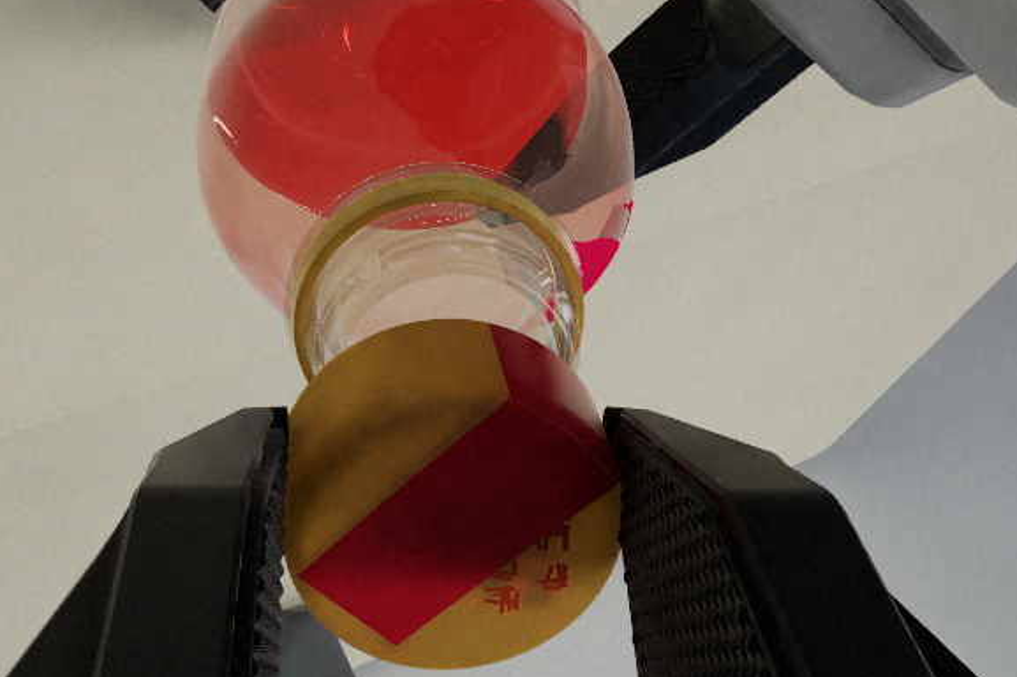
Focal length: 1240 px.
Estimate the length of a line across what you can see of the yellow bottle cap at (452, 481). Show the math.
Actual size: about 3.1 cm
Edges: (452, 319), (452, 669)
Apparent size = 669 - 319 = 350 px
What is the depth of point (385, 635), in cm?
10.6
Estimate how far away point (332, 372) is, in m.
0.11
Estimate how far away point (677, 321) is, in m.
0.56
